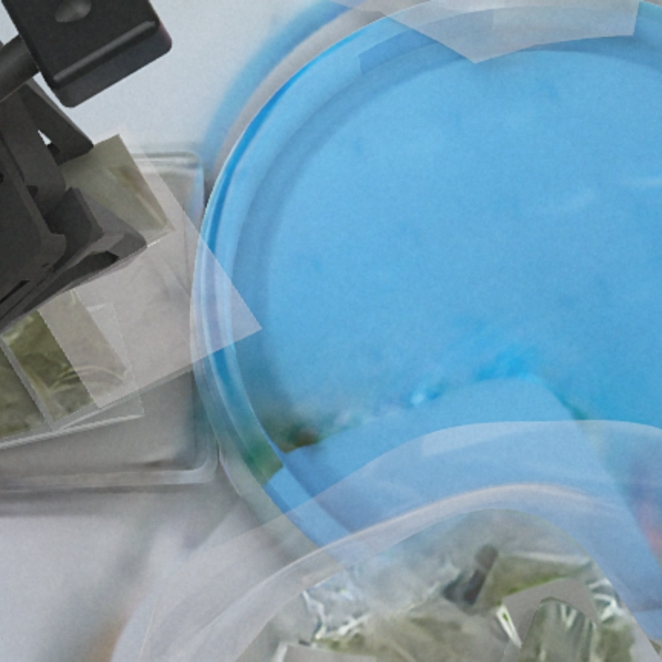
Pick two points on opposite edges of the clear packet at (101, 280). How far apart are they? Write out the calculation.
Real span ≈ 6.6 cm
Edges: (43, 317), (192, 223)
Span in pixels = √((192 - 43)² + (317 - 223)²) = 176 px
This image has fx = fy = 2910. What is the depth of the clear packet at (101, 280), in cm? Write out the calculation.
Distance from the camera = focal length × real span / span in pixels = 2910 × 6.6 / 176 = 109.1 cm
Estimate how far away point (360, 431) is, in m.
1.275
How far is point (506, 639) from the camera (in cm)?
110.2
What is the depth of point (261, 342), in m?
1.297
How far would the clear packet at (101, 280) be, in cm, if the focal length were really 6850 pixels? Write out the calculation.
Distance from the camera = focal length × real span / span in pixels = 6850 × 6.6 / 176 = 256.9 cm
